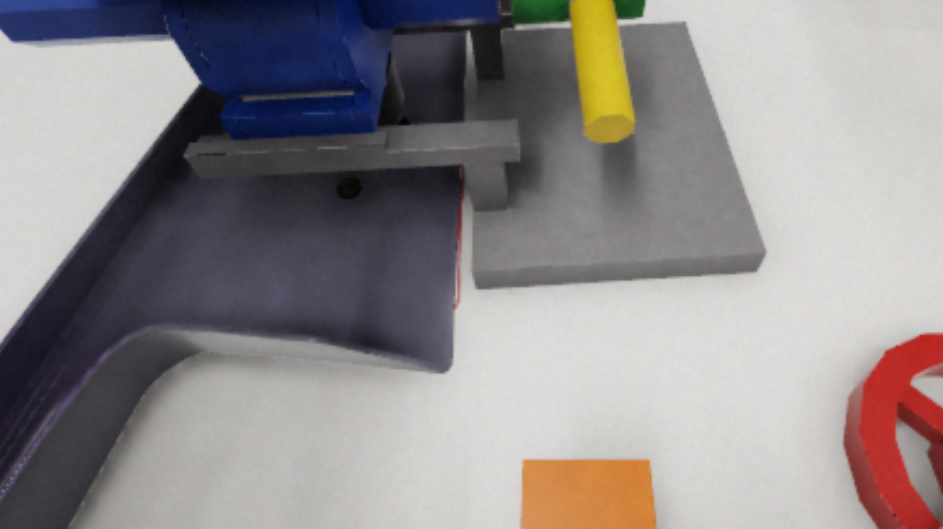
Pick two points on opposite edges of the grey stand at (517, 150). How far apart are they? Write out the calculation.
Real size ≈ 18.4 cm
Endpoints: (196, 170), (727, 138)
Size in pixels = √((727 − 196)² + (170 − 138)²) = 532 px
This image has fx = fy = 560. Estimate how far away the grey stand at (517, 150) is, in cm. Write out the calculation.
Distance = focal length × real size / size in pixels = 560 × 18.4 / 532 = 19.4 cm
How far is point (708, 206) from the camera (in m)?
0.200
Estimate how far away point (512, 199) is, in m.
0.202
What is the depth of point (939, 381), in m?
0.174
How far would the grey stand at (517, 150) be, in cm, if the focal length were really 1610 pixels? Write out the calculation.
Distance = focal length × real size / size in pixels = 1610 × 18.4 / 532 = 55.7 cm
